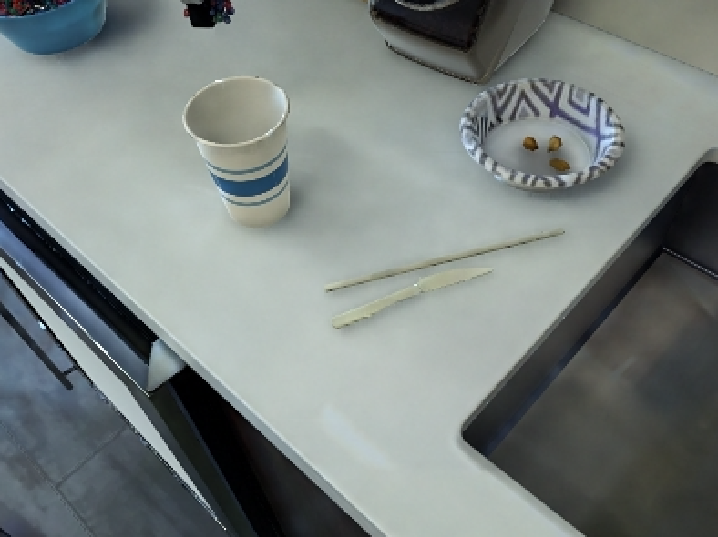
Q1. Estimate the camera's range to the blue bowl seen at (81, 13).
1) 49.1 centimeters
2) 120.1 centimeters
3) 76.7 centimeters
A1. 3)

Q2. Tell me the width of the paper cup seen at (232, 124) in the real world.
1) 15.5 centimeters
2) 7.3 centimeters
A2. 2)

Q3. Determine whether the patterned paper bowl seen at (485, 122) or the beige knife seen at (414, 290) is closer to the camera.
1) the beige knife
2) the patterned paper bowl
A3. 1)

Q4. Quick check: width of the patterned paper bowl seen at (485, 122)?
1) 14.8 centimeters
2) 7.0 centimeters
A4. 1)

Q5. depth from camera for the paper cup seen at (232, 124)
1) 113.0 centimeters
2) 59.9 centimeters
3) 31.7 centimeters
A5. 2)

